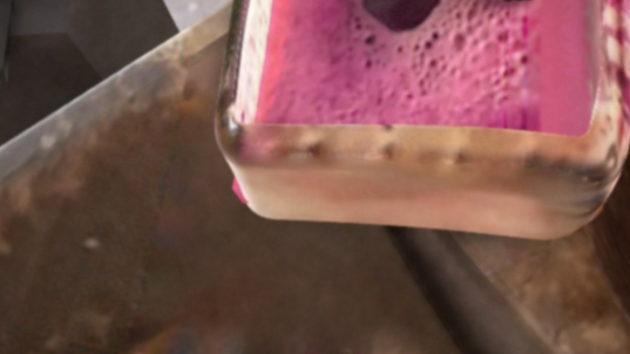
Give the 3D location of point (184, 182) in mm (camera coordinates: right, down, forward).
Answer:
(-78, 3, 521)

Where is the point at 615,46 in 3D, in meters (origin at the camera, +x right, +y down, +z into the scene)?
(0.130, -0.057, 0.354)

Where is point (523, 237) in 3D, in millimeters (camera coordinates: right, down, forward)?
(108, 31, 431)

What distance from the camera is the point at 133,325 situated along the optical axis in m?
0.516

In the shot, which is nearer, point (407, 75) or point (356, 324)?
point (407, 75)

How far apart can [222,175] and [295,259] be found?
2.71 inches

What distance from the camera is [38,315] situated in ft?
1.672

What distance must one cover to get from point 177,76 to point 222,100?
0.144 m

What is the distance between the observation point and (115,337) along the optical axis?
1.689 feet

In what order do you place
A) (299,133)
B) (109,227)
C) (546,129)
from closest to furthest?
(299,133) → (546,129) → (109,227)

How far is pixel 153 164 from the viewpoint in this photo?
1.700ft

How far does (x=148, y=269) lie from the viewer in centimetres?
51.8

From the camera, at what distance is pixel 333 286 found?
533 mm

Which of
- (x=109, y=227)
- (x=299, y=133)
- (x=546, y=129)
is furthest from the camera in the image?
(x=109, y=227)

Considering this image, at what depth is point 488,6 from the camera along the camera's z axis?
0.465 meters

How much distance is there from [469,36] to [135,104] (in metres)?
0.198

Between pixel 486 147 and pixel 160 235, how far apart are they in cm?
24.8

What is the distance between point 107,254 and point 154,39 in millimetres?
256

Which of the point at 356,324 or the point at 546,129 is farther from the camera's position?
the point at 356,324

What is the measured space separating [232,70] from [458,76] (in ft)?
0.451

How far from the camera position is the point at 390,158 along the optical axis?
0.345 m

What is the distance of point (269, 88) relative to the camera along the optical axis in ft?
1.522
